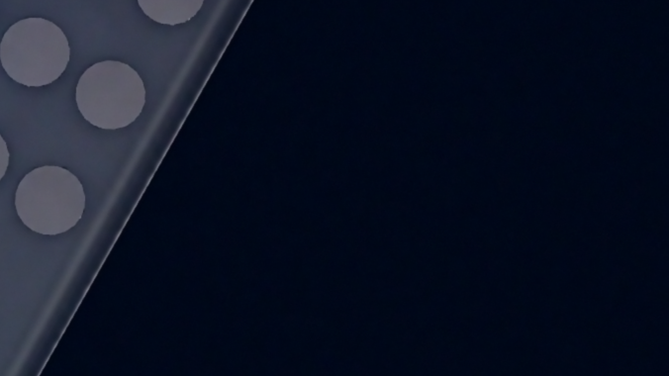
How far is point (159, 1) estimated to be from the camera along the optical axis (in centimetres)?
27.5

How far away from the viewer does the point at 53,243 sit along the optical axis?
27.4cm

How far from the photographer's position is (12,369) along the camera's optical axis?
10.76 inches

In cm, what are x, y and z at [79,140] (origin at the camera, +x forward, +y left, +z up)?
(27.5, 2.9, 0.6)

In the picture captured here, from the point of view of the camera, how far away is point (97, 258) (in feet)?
0.906

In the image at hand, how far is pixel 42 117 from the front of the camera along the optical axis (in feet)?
0.901

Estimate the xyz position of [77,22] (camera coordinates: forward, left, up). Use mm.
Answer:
(275, 30, 19)

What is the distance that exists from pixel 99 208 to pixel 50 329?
0.015 m

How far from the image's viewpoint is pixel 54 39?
27.4 cm

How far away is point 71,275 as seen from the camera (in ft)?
0.901

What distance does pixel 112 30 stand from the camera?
10.84 inches

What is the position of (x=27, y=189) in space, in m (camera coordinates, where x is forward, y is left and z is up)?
(0.273, 0.035, 0.000)

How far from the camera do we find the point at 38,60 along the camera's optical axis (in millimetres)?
274
